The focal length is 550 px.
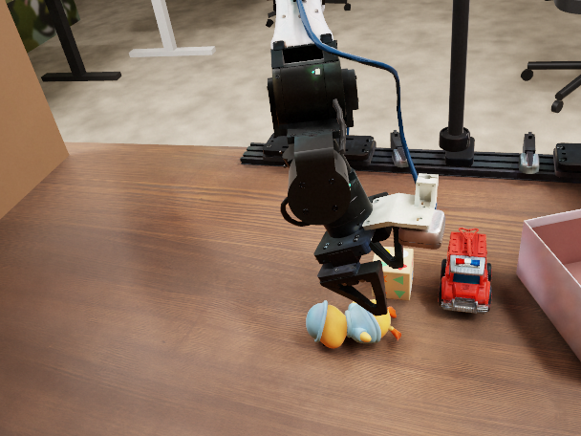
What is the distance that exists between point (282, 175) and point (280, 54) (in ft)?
1.606

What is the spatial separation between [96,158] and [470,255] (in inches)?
32.24

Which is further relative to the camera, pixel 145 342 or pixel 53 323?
pixel 53 323

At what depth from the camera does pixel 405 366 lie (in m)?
0.654

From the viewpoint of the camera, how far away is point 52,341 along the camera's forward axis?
75.4 cm

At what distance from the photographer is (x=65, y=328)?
30.38 inches

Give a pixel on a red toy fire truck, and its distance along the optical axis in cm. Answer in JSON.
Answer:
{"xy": [462, 292], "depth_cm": 67.6}

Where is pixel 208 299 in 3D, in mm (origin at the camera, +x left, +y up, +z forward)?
(117, -116, 783)

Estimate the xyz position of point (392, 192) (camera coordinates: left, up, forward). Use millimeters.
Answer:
(-171, 43, 935)

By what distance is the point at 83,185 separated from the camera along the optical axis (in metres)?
1.082

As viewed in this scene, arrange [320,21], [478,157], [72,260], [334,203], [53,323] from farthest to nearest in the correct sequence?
1. [478,157]
2. [72,260]
3. [53,323]
4. [320,21]
5. [334,203]

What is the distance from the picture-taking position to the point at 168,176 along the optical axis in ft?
3.511

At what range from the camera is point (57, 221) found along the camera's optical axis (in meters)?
0.993

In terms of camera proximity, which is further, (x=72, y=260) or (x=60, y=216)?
(x=60, y=216)

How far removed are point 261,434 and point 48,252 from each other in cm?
52.3

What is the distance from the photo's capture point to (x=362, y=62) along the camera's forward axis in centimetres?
50.0

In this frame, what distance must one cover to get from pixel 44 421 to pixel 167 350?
0.165 m

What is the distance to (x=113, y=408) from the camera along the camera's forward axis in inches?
25.76
